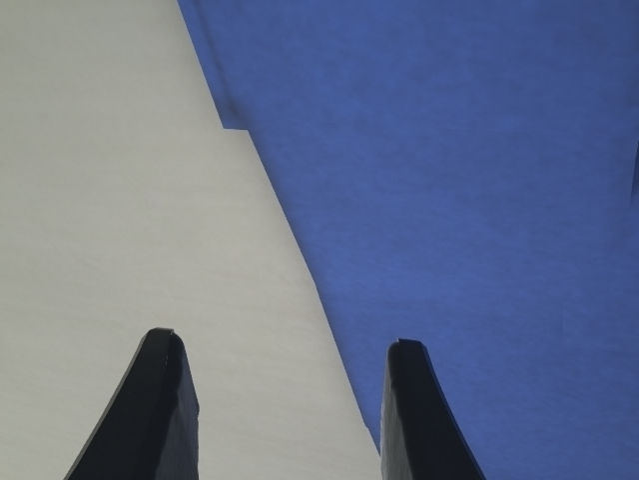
What's the z-distance of point (574, 43) from the camera? Approximately 11.6cm
What's the distance from my viewpoint to point (256, 61)? Approximately 14.2cm
please estimate depth for point (317, 76) Approximately 13.9cm
Tell me the distance from the camera to point (543, 204). Approximately 14.6cm
Nearer to camera: point (49, 365), or point (177, 128)? Point (177, 128)
